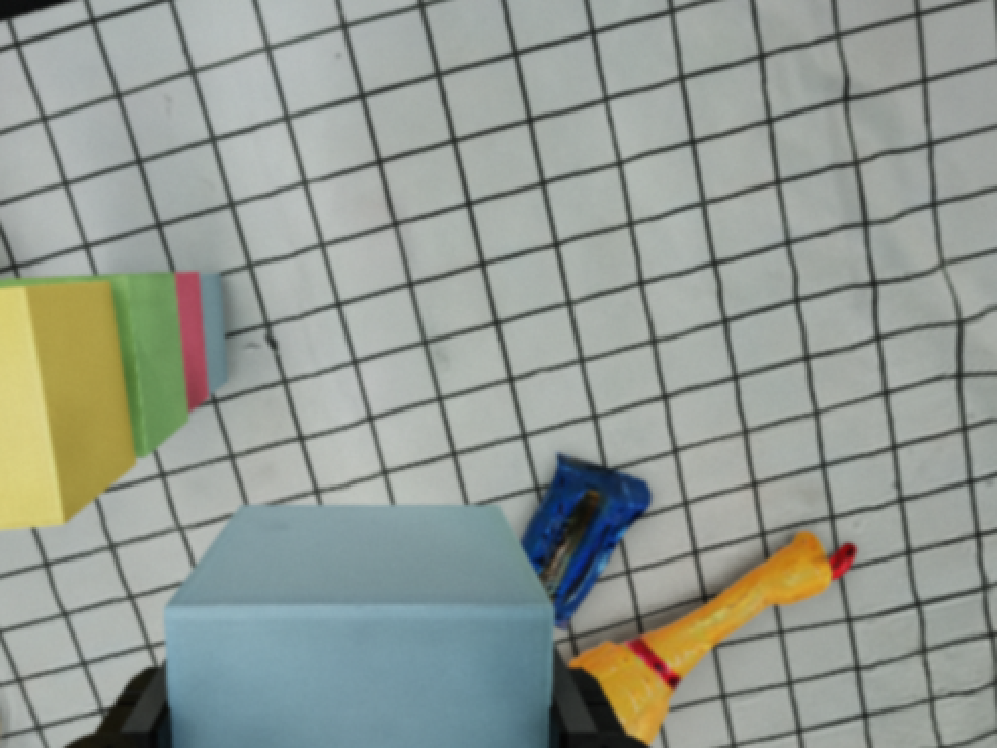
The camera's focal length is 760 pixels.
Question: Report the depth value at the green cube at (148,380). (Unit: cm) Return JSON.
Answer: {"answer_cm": 30.2}

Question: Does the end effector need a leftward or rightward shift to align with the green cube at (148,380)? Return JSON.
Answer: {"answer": "left"}

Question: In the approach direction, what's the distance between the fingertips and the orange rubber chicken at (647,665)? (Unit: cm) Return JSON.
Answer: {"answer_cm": 30.5}

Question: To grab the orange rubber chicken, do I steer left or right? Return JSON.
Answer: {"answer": "right"}

